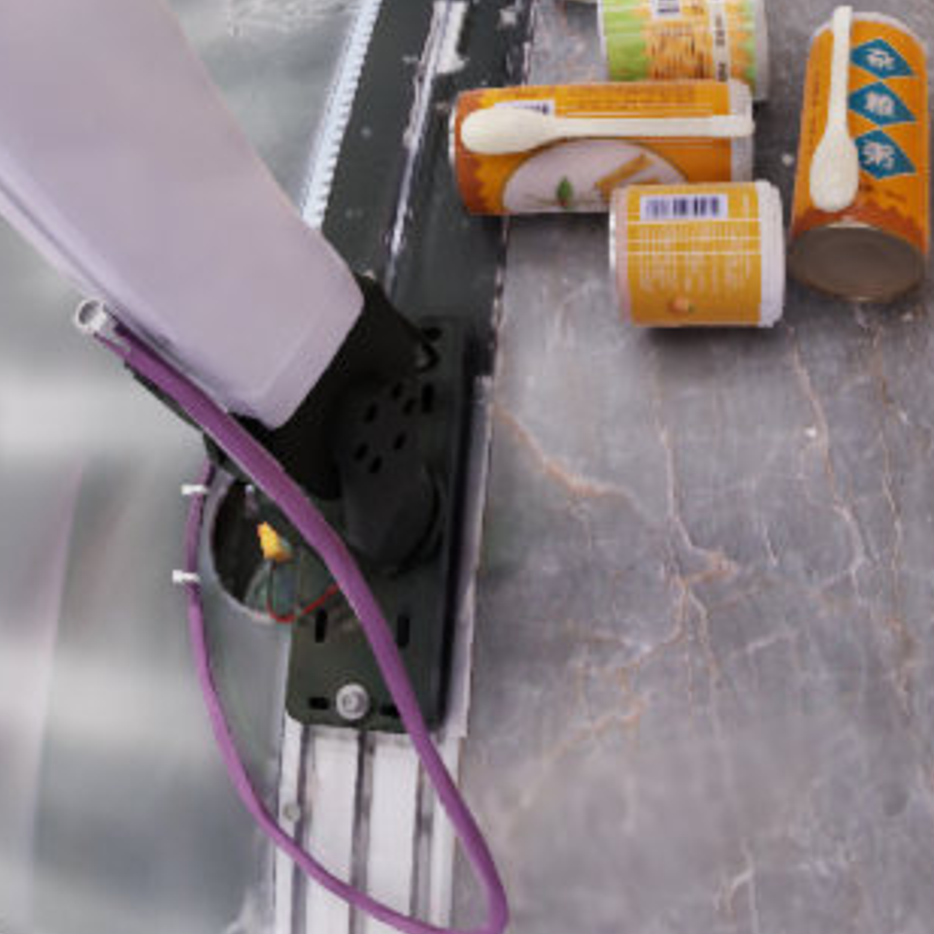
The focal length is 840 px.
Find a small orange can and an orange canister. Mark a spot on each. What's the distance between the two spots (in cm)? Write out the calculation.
Small orange can: pixel (677, 241), depth ≈ 35.4 cm
Orange canister: pixel (532, 137), depth ≈ 37.4 cm
Gap in the image plane ≈ 8.5 cm
Depth gap = 37.4 − 35.4 = 2.0 cm
Distance = √(gap in the image plane² + depth gap²) = √(8.5² + 2.0²) = 8.7 cm
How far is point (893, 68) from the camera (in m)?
0.371
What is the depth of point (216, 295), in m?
0.197
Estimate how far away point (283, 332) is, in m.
0.221
